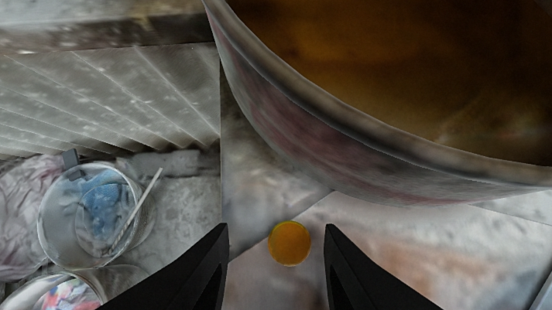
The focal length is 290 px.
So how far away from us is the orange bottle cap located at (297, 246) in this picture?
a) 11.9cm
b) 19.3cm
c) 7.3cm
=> a
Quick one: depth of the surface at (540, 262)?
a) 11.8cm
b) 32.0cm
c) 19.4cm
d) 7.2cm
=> a
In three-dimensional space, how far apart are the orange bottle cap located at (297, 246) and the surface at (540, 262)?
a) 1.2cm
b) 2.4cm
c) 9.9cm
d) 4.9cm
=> c
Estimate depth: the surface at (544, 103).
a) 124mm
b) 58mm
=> a
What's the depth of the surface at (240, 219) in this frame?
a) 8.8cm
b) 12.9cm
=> b
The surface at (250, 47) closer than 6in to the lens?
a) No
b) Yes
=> b
